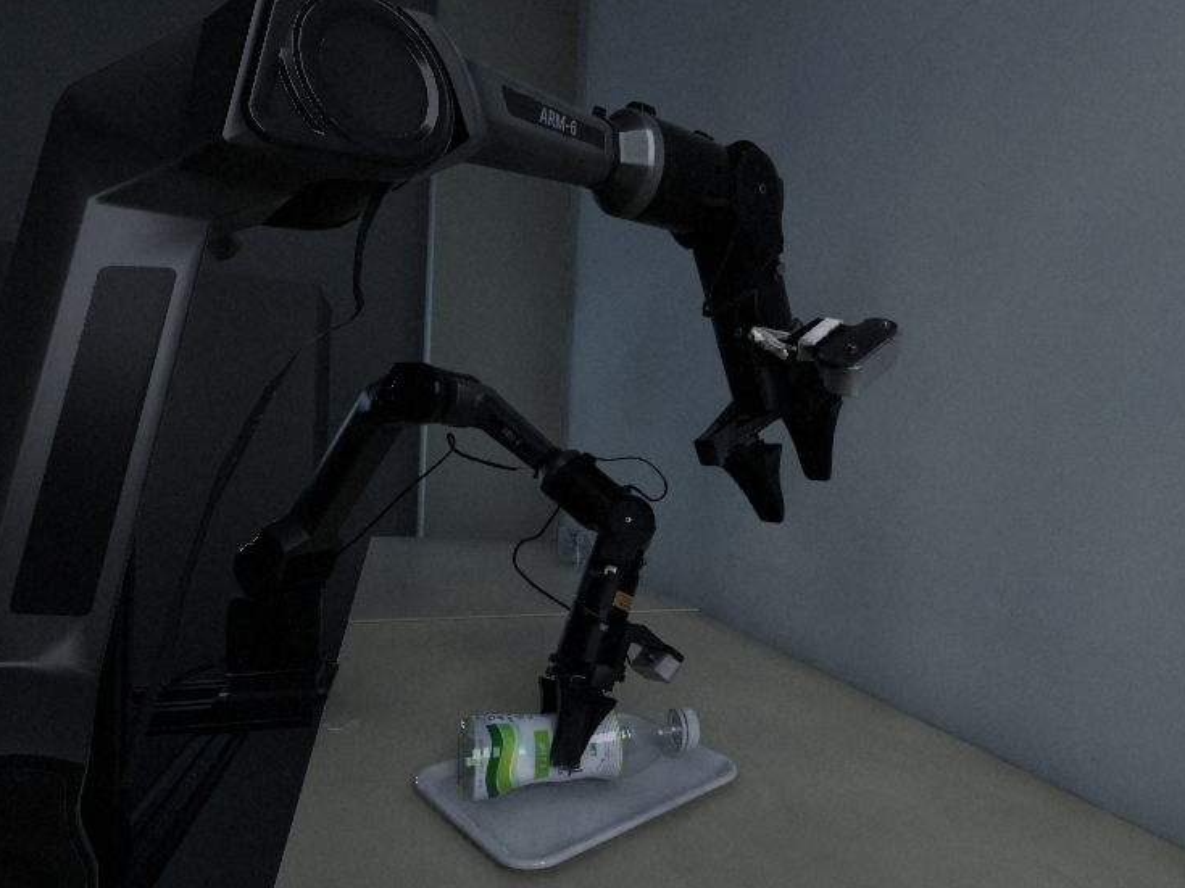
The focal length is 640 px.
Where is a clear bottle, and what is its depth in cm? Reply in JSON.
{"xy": [629, 730], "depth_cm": 58.7}
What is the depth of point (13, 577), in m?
0.191
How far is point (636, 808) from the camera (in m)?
0.557
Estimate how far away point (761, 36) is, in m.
1.244
